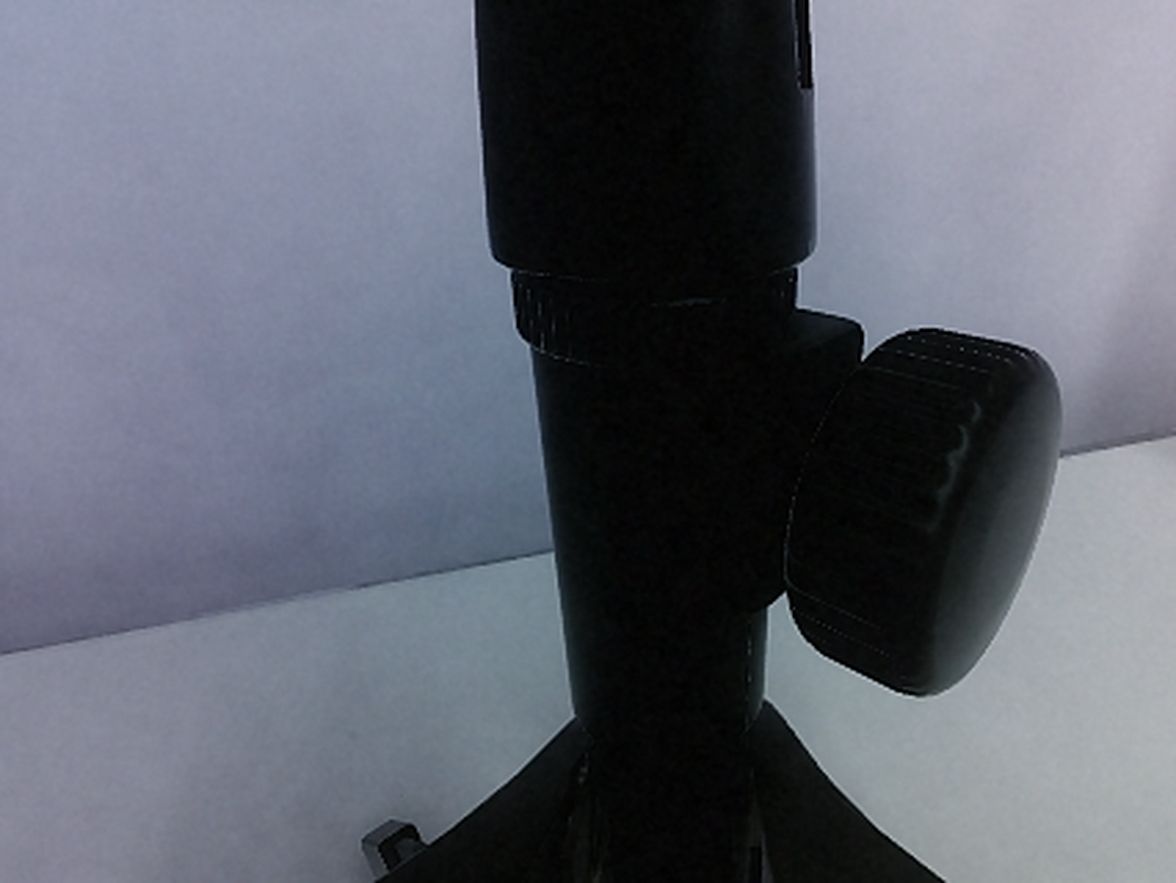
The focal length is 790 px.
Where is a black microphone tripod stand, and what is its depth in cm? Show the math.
Position in the image: (677, 550)
Opposite edges: (541, 452), (1045, 361)
Span in the image = √((1045 - 541)² + (452 - 361)²) = 512 px
Real span ≈ 3.3 cm
Distance from the camera = focal length · real span / span in the image = 790 · 3.3 / 512 = 5.1 cm
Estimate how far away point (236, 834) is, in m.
0.20
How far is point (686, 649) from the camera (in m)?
0.06
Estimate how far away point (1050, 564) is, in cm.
30.2
